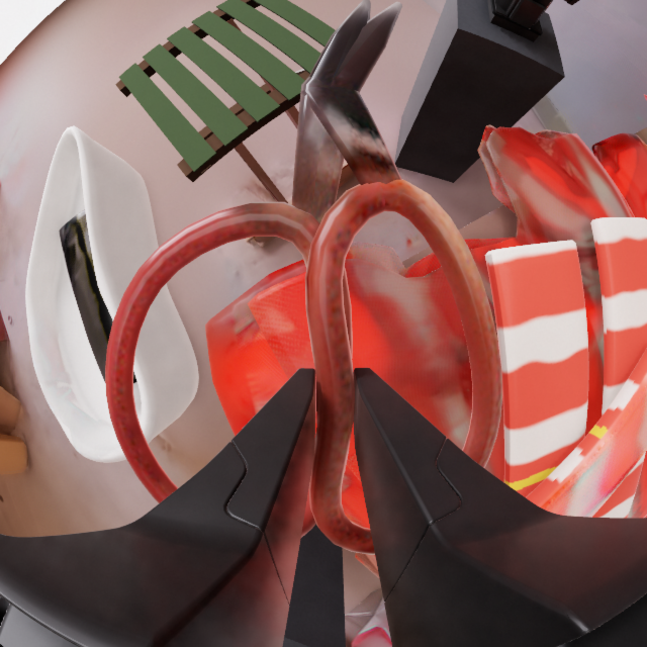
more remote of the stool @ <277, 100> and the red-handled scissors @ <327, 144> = The stool
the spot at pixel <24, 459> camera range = 68.0 centimeters
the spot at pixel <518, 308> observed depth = 16.1 centimeters
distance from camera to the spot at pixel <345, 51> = 6.9 centimeters
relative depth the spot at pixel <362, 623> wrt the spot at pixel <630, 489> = 47.6 centimeters
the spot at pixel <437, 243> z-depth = 7.1 centimeters
